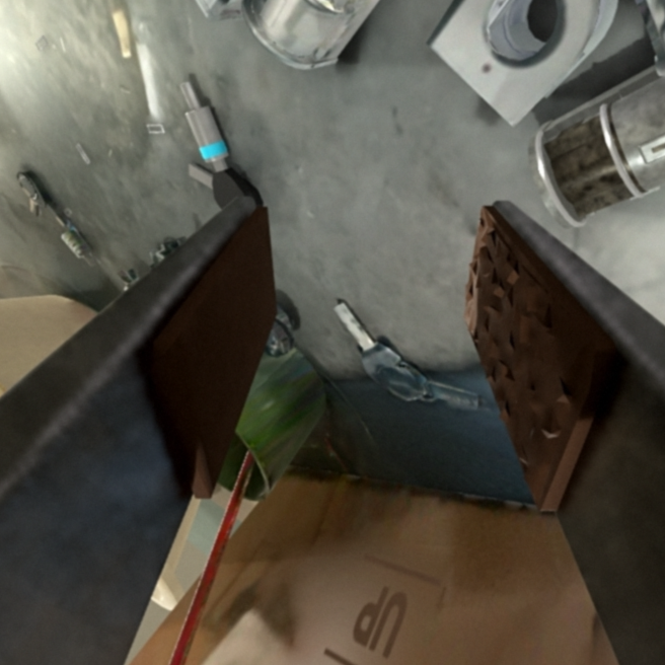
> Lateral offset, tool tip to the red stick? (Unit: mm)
70mm to the left
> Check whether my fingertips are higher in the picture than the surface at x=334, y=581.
yes
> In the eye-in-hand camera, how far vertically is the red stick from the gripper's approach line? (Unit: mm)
162mm down
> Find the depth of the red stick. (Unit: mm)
181mm
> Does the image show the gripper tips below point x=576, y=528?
no
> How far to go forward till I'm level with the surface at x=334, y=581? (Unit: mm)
48mm
